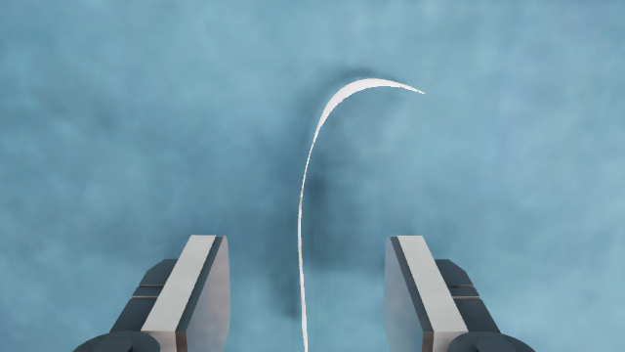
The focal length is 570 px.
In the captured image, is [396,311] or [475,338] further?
[396,311]

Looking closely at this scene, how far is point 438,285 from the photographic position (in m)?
0.10

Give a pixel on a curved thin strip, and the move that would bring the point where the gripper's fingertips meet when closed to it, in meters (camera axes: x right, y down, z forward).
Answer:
(351,89), offset (0.009, -0.041, 0.001)

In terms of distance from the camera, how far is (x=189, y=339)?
8.5 cm

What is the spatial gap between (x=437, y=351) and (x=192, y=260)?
46 mm

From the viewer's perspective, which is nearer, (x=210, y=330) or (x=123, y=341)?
(x=123, y=341)

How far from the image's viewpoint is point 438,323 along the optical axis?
8.5cm

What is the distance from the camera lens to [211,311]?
0.334 ft

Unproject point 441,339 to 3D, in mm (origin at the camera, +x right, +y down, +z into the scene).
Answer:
(19, 24, 83)

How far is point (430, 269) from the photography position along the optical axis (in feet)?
0.33

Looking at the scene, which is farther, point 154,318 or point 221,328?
point 221,328

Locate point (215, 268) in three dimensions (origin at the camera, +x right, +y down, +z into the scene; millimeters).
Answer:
(-18, 17, 105)

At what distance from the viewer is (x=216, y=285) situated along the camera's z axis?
106mm

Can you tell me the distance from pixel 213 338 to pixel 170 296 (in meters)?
0.02

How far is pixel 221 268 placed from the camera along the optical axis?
0.366ft

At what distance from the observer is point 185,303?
0.09m
